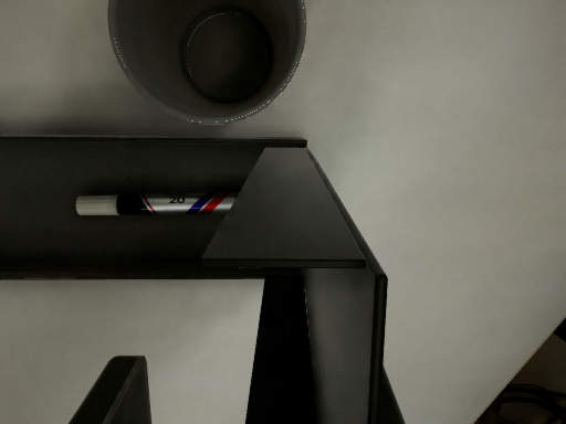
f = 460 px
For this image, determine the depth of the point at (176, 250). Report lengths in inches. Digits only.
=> 13.5
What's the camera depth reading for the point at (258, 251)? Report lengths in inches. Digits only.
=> 3.0
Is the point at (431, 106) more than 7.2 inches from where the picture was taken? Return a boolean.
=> True
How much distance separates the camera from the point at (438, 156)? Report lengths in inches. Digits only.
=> 13.4
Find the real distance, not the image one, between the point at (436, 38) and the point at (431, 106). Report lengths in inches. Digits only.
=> 1.9
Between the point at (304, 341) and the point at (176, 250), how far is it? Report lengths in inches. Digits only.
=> 6.2
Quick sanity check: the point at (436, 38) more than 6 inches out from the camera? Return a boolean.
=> True
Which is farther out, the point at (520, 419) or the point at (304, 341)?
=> point at (520, 419)
